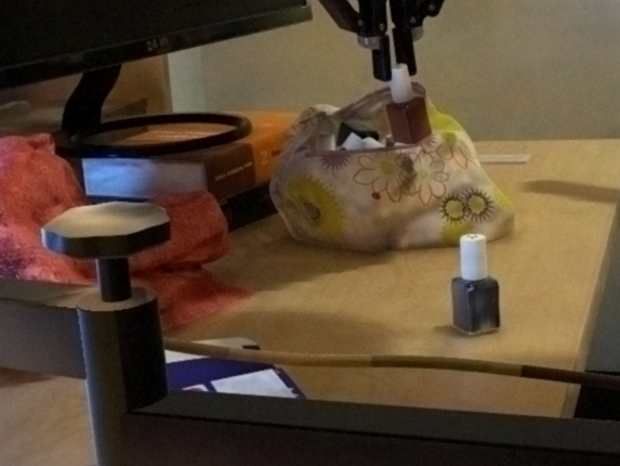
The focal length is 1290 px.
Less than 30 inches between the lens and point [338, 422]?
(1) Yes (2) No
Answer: 1
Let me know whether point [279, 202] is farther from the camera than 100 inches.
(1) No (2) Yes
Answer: 1
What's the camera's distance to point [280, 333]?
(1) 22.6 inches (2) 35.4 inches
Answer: 2
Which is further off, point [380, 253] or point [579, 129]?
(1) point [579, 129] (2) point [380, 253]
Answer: 1
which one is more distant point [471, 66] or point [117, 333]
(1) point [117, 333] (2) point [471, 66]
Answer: 2
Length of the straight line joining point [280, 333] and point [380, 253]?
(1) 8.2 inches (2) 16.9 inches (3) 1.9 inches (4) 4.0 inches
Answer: 1
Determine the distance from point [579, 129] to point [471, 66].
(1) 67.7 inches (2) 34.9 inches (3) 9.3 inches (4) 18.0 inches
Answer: 3
